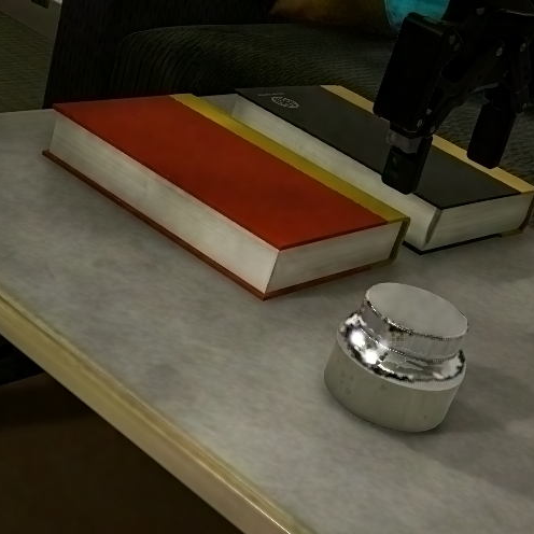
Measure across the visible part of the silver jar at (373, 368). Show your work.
True size ~ 7.6 cm
Edge pixels: (330, 352), (452, 400)
Apparent size = sqrt((452 - 330)**2 + (400 - 352)**2) = 131 px
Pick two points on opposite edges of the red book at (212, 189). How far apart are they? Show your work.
True size ~ 26.5 cm
Edge pixels: (60, 103), (359, 272)
Apparent size = sqrt((359 - 60)**2 + (272 - 103)**2) = 343 px
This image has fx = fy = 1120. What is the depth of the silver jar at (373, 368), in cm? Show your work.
Distance = focal length * true size / apparent size = 1120 * 7.6 / 131 = 65.0 cm
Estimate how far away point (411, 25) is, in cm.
60.1
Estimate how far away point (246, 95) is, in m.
1.00
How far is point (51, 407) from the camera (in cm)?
104.9
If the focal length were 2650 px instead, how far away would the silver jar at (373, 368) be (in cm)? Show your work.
Distance = focal length * true size / apparent size = 2650 * 7.6 / 131 = 153.7 cm
